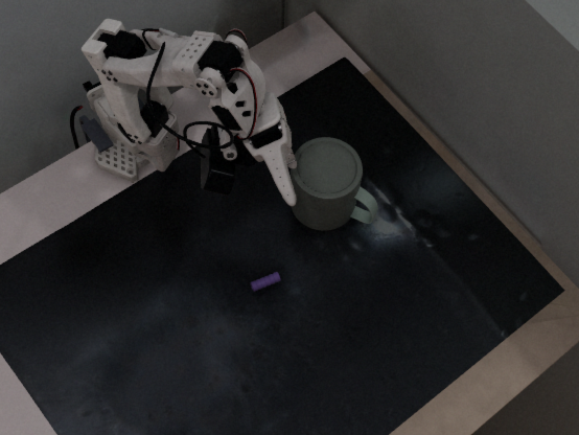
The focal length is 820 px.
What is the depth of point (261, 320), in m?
1.01
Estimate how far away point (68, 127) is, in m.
1.17
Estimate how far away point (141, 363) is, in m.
0.97
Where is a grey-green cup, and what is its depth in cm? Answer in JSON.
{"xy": [332, 183], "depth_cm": 99.3}
